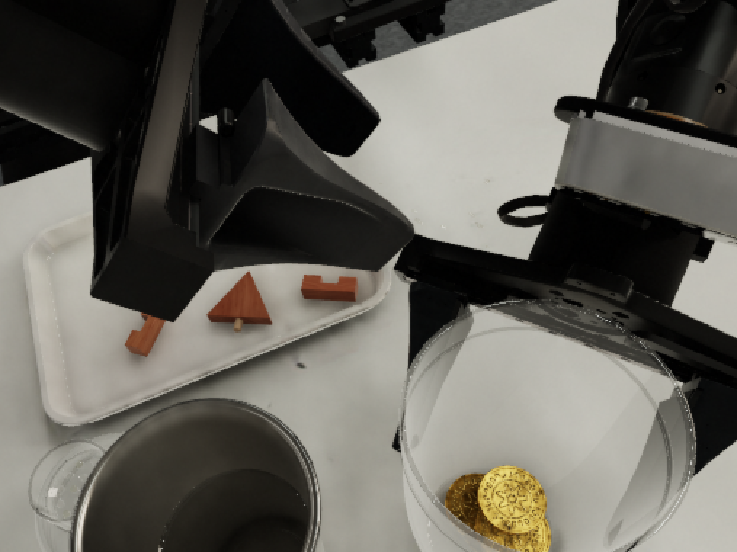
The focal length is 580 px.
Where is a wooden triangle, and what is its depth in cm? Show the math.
Pixel: (247, 295)
Endpoints: (209, 320), (261, 297)
Span in the image = sqrt((261 - 209)^2 + (320 - 297)^2) = 57 px
True span: about 3.8 cm
Depth = focal length * true span / span in the image = 580 * 3.8 / 57 = 38.7 cm
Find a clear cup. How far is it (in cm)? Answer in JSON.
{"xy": [558, 413], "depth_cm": 25.2}
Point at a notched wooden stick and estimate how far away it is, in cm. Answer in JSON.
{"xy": [141, 345], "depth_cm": 37.7}
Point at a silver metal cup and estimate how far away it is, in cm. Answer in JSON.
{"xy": [231, 494], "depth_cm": 26.6}
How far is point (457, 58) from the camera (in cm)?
50.7
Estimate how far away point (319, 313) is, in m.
0.39
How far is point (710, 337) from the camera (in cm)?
21.5
